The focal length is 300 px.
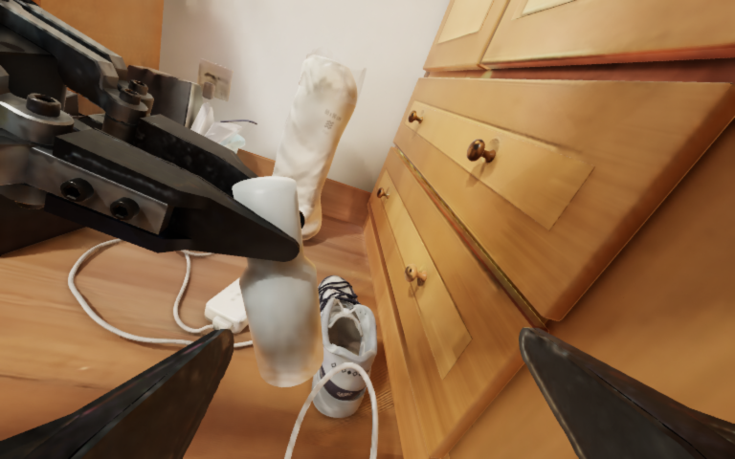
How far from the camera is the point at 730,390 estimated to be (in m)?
0.16

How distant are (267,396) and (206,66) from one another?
83.4 centimetres

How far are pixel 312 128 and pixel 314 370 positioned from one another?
64.2 cm

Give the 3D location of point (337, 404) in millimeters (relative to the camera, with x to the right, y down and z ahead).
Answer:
(-44, 252, 429)

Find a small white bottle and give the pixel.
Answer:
(287,319)

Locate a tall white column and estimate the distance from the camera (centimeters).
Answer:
(334,100), 65.1 centimeters

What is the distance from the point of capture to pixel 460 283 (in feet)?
1.22

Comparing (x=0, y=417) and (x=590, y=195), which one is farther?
(x=0, y=417)

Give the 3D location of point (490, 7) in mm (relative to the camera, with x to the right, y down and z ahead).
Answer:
(214, -387, 517)

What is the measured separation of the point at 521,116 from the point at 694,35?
0.16 metres

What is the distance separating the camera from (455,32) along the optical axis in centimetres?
65.1

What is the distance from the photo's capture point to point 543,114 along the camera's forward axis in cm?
31.8

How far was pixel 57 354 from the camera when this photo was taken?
0.38 metres

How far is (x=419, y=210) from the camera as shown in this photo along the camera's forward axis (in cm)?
56.0

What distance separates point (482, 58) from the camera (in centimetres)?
49.0

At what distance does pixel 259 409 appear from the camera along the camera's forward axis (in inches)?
16.02

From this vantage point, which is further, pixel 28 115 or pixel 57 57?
pixel 57 57

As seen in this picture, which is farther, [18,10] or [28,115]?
[18,10]

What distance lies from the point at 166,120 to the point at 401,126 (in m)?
0.82
